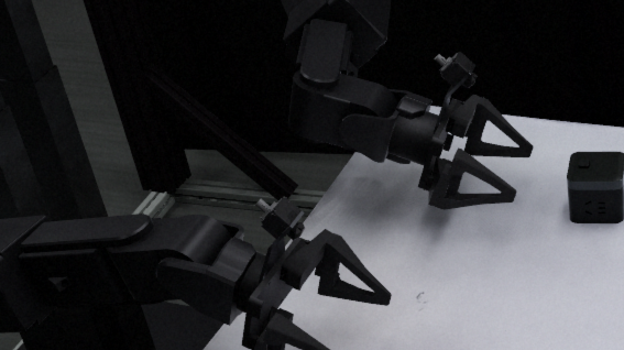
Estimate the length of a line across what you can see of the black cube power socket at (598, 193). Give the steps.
Physical size ≈ 7.9 cm
Opposite edges: (598, 151), (598, 223)
Apparent size = 223 − 151 = 72 px
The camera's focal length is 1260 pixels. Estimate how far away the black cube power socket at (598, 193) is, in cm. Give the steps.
Distance = focal length × physical size / apparent size = 1260 × 7.9 / 72 = 138.2 cm
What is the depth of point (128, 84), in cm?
256.9
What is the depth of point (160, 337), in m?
2.016
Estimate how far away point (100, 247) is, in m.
1.191
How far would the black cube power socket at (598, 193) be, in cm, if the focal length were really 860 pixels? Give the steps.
Distance = focal length × physical size / apparent size = 860 × 7.9 / 72 = 94.4 cm
